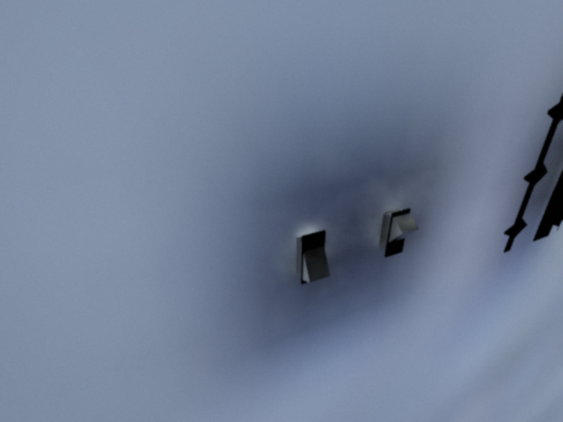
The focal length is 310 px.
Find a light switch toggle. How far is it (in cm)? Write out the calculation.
Location: (310, 272)
Opposite edges: (310, 249), (317, 280)
Apparent size = √((317 − 310)² + (280 − 249)²) = 32 px
Actual size ≈ 1.3 cm
Distance from the camera = focal length × actual size ÷ apparent size = 310 × 1.3 ÷ 32 = 12.6 cm
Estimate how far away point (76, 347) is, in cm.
10.7
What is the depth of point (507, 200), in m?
0.186
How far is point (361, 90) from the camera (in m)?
0.113
